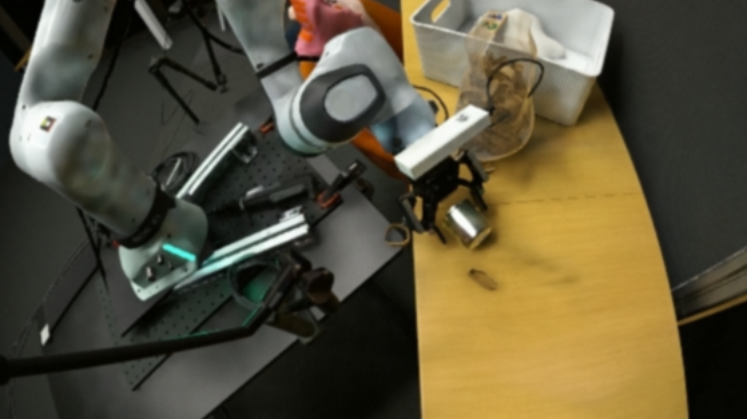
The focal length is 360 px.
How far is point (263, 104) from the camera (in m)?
0.806
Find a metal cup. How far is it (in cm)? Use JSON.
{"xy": [460, 227], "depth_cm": 56.0}
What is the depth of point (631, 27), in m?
0.613
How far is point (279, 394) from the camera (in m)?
1.213
